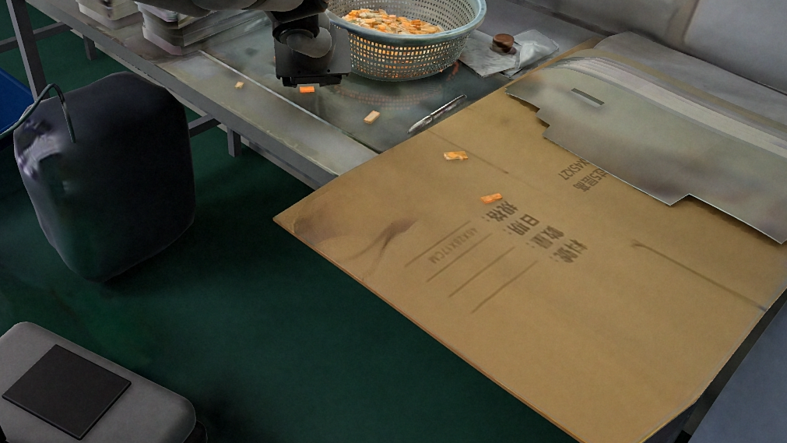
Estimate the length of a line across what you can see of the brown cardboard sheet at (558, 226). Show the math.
Actual span: about 45.9 cm
Edge pixels: (433, 126), (726, 361)
Span in pixels = sqrt((726 - 433)^2 + (361 - 126)^2) = 376 px
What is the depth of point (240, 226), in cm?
204.5
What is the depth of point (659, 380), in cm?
66.4
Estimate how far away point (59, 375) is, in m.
1.403
